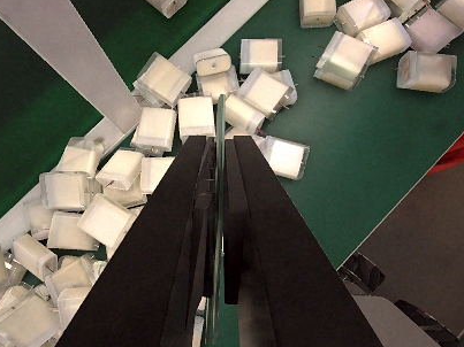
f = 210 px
1. Which way and how far, horizontally and vertically, to line the fingers up with the stand pole at (48, 6)? Answer in a sentence.
Centering the claw on the stand pole at (48, 6) means moving it 10.9 cm left and 7.1 cm up.
2. does the tool need to go right to center on the white block at (153, 117)
Answer yes or no.
No.
3. What is the depth gap between the gripper fingertips and the stand pole at (48, 6), along the approach direction only? Answer in a sentence.
The gripper's remaining advance to be level with the stand pole at (48, 6) is 9.0 cm.
4. How much approach distance remains between the fingertips and the white block at (153, 117)? Answer in a sentence.
Ignoring sideways offset, the white block at (153, 117) is ahead of the fingertips along the tool axis by 17.9 cm.
